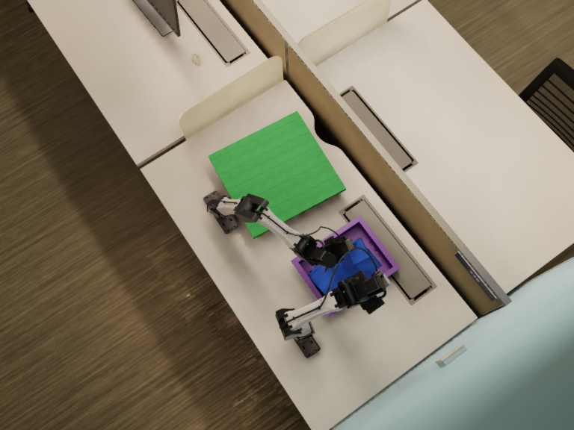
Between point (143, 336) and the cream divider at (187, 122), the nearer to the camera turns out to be the cream divider at (187, 122).
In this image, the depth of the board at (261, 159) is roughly 240 cm.
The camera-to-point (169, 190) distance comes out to 248 cm.
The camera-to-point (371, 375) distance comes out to 220 cm.
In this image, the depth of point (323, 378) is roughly 220 cm.
